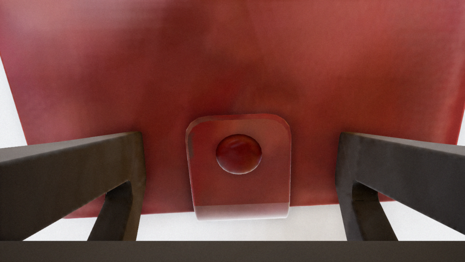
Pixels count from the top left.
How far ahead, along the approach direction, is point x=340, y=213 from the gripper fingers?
0.7 in

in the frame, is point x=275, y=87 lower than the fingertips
no

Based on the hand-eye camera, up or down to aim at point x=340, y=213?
down

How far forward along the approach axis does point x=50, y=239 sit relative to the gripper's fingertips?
0.7 in

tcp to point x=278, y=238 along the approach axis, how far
0.7 in

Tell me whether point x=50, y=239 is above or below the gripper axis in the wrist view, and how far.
1.6 in down

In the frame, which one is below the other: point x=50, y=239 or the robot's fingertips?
point x=50, y=239

